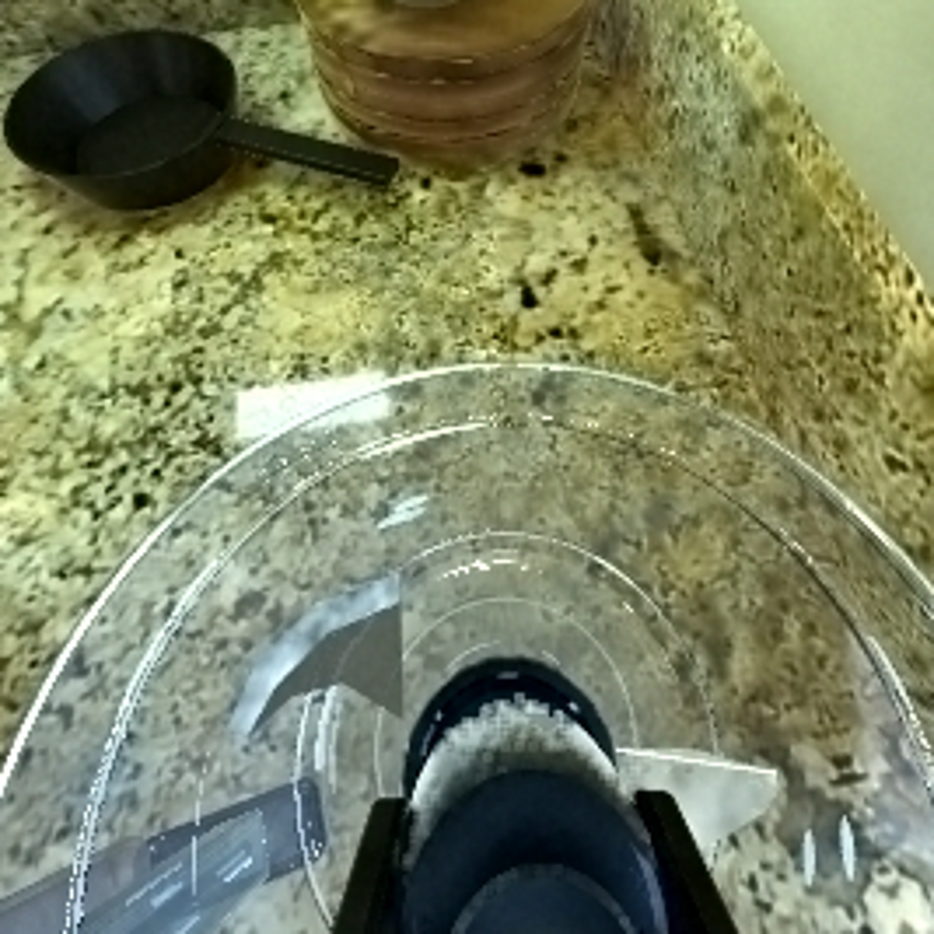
Distance from the fingertips to the round wooden board at (421, 113): 0.35 metres.
